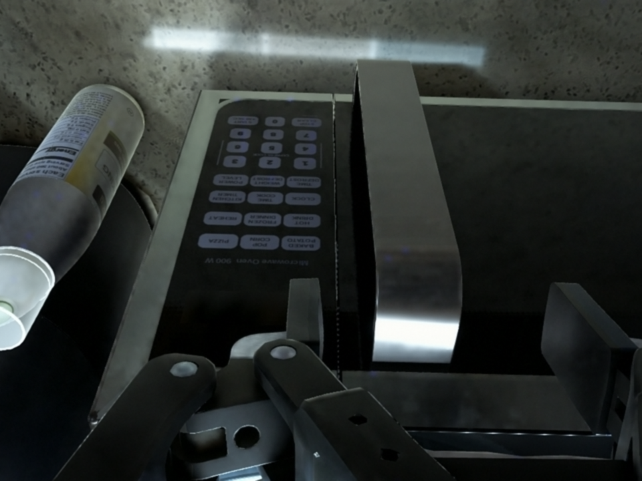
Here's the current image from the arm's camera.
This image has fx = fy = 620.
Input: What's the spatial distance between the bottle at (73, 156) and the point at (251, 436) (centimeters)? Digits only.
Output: 28.8
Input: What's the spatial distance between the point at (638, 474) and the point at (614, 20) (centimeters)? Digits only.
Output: 39.1
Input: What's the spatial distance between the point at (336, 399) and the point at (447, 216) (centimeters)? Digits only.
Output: 15.2
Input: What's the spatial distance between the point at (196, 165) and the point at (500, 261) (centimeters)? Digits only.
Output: 16.5
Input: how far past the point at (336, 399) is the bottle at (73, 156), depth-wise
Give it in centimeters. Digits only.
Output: 26.3
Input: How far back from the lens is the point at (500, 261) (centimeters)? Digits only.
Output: 27.7
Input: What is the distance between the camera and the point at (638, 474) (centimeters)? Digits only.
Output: 8.5
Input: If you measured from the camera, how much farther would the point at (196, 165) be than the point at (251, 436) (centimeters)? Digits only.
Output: 21.0
